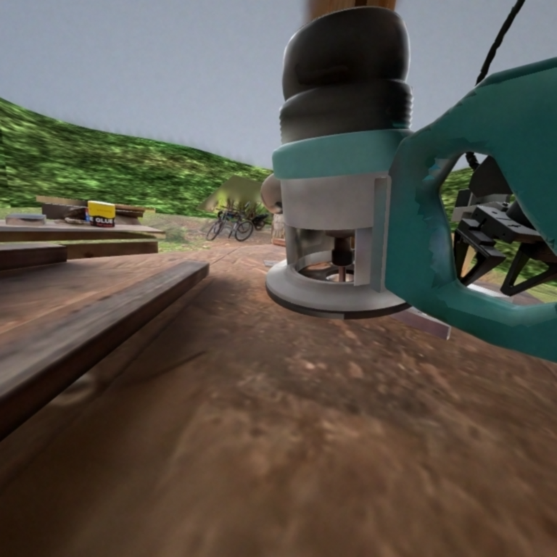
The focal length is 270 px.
Operator: Range to the dark wood strip at (72, 334) in centimeters? Just the number.
Robot: 11.5
Operator: Is the spot at pixel (273, 196) farther from the camera than the spot at pixel (496, 112), or is it the other way around?
Robot: spot at pixel (273, 196)
Operator: Let me know the depth of the yellow can at (107, 210). (in centimeters) Just the number.
Robot: 101.1
Operator: Would you say the spot at pixel (267, 261) or the spot at pixel (487, 91) is farther from the camera?
Robot: spot at pixel (267, 261)
Operator: 30 cm — is the spot at pixel (78, 361) closer than that to the camera? Return a boolean.
Robot: true
Operator: What's the depth of the spot at pixel (362, 139) in this frame in centimeters? Just the number.
Robot: 17.1
Operator: How far is the spot at pixel (391, 310) from where the picture was taken in centimeters? Just the number.
Robot: 19.9
